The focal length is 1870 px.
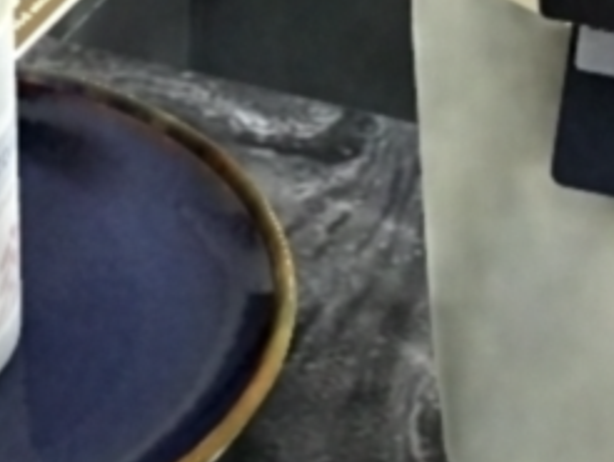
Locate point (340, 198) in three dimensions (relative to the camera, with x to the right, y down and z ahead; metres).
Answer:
(0.010, -0.010, 0.552)

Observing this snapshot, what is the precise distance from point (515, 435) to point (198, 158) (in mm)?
193

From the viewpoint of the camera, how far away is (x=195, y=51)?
2.545ft

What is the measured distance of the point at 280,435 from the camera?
46.5cm

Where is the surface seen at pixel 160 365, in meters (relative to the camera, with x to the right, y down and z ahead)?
(-0.036, 0.034, 0.469)

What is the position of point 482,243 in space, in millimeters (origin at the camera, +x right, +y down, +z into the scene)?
(31, 2, 329)

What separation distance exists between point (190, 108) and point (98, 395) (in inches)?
5.99

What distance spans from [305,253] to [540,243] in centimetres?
21.0

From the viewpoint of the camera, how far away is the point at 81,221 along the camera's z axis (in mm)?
519

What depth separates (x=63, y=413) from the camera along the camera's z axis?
1.488ft

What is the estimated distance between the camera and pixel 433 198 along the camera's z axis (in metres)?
0.34

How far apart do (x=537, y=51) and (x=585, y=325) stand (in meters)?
0.06

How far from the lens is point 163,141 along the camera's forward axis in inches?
20.94

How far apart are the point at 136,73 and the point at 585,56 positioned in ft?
1.13

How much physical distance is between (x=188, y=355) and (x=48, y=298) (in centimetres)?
4.5

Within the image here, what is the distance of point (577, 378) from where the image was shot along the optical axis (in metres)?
0.34

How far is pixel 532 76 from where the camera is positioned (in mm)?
305

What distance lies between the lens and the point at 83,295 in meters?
0.49
